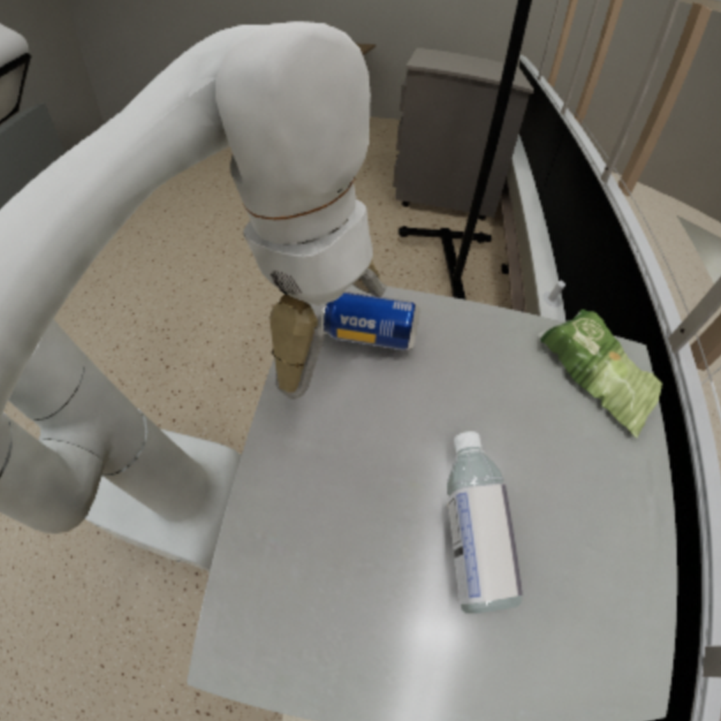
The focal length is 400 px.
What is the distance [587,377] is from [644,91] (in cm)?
83.4

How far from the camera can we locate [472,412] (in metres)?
0.49

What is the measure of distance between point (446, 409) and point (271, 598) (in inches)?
12.12

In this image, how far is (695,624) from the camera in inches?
13.51

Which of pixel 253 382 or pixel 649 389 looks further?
pixel 253 382

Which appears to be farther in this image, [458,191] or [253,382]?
[458,191]

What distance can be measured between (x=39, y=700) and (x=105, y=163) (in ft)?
6.01

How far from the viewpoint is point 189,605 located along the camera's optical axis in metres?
1.05

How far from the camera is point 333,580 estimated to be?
371mm

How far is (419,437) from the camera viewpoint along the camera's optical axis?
0.47m

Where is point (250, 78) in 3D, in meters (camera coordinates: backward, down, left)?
(-0.153, -0.136, 0.052)

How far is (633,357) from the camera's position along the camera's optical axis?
1.814 feet

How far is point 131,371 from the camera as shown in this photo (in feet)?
5.16

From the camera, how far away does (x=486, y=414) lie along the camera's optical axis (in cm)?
48.8

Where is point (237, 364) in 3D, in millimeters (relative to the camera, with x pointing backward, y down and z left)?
(-1588, 10, 505)

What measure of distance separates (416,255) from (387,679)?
1904 millimetres

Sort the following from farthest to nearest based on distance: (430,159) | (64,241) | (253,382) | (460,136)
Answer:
(430,159) > (460,136) > (253,382) > (64,241)
